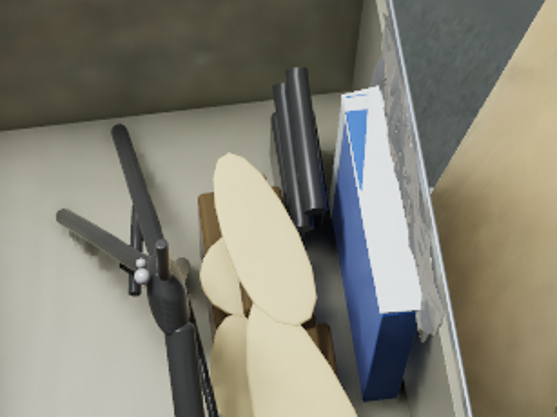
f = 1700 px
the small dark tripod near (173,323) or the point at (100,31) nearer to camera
The small dark tripod near (173,323).
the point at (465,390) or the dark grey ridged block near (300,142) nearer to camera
The point at (465,390).
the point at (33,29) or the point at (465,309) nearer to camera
The point at (33,29).
